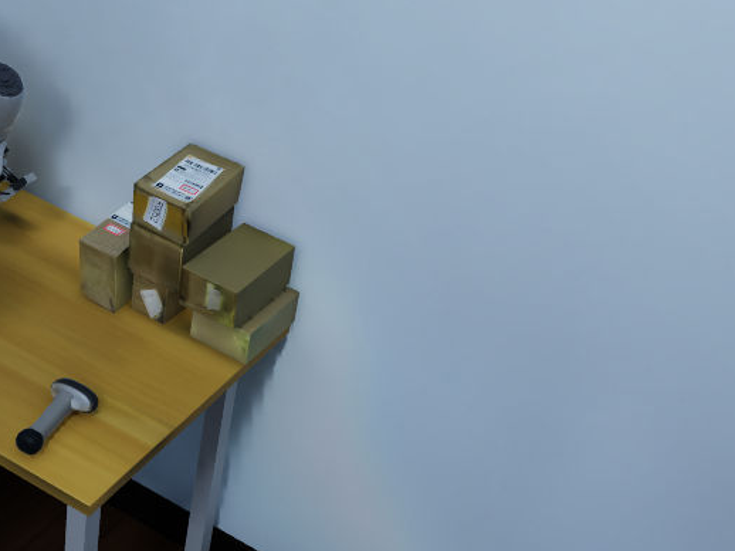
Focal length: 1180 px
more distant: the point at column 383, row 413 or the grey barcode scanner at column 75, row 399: the point at column 383, row 413
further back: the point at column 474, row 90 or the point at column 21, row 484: the point at column 21, row 484
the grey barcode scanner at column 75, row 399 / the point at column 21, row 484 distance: 1.0 meters
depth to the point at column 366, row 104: 1.9 meters
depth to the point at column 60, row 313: 2.1 meters
